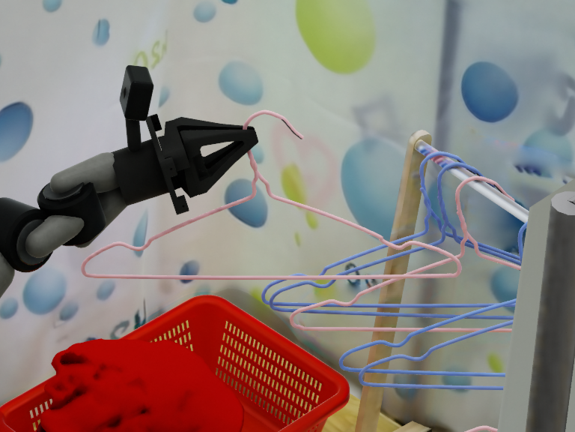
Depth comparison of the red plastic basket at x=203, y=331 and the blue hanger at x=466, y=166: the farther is the red plastic basket.
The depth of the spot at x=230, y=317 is 2.40 m.
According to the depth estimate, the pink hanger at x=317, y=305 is 2.15 m from the camera.
